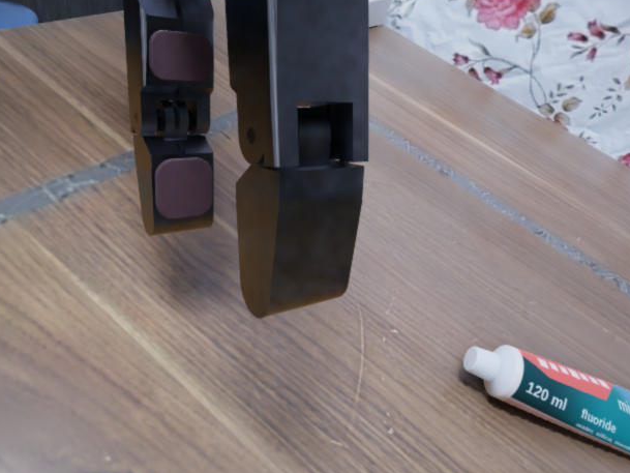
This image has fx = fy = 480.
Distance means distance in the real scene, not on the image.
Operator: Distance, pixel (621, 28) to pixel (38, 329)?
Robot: Around 70.9 cm
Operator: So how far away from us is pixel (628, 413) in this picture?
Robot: Around 32.4 cm
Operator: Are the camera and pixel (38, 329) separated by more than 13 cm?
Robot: Yes
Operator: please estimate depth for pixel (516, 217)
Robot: Around 48.8 cm
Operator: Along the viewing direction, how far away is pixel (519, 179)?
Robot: Around 54.3 cm
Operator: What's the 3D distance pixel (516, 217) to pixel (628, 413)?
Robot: Around 21.6 cm
